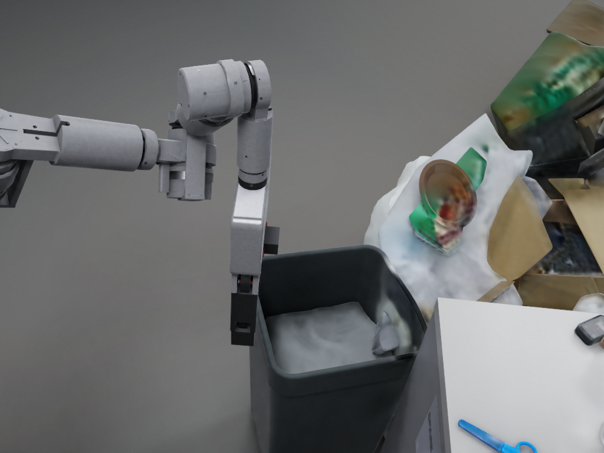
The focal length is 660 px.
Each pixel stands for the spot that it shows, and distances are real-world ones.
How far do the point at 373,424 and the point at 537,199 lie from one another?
0.920m

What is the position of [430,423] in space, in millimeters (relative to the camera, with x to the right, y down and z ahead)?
(230, 351, 1183)

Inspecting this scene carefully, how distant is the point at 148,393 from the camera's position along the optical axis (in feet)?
6.491

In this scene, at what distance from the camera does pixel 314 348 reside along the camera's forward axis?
5.290ft

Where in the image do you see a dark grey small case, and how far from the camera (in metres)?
[588,333], 1.187 metres

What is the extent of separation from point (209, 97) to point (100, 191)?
1.887 metres

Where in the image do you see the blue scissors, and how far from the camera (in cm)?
(472, 430), 104.7 cm

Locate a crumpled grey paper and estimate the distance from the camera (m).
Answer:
[381,345], 1.550 m

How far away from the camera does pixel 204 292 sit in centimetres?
226.8

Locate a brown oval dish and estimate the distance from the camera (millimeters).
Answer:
(452, 186), 1872 millimeters

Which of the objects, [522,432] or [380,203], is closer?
[522,432]

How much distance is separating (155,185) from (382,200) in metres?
1.069

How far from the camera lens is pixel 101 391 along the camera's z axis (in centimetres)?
196.9

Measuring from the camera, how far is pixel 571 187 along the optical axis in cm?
228.6

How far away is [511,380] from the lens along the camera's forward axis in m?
1.129

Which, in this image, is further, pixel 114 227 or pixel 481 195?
pixel 114 227

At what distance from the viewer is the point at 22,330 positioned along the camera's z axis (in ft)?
6.873

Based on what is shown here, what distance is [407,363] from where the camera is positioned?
1408 mm

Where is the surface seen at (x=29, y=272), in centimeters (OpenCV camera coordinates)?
(-92.8, 15.8, 225.9)

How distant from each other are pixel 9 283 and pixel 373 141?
63.01 inches

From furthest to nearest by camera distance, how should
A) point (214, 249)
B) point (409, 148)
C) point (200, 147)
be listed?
point (409, 148) → point (214, 249) → point (200, 147)
